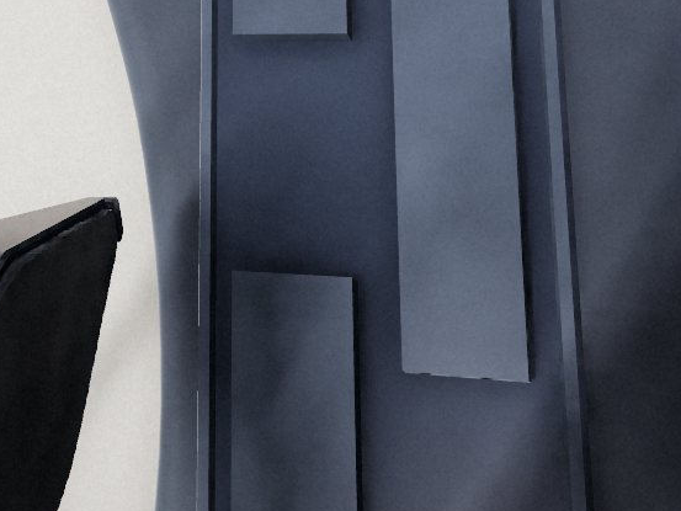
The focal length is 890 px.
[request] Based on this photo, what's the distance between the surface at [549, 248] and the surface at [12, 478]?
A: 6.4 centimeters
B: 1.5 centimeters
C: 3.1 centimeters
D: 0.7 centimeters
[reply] A
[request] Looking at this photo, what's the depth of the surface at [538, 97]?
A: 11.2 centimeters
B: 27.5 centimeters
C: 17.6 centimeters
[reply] A
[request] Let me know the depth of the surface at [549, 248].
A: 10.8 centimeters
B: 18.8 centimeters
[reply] A
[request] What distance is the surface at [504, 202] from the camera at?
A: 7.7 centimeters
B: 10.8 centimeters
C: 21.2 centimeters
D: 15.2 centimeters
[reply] B
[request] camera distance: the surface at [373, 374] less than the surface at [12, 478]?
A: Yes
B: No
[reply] B
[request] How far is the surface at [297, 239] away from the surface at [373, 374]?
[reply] 2.1 centimeters
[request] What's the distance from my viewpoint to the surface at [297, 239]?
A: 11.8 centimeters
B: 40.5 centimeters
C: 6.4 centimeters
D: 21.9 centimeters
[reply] A
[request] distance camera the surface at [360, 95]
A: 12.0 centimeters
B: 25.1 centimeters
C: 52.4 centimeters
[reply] A
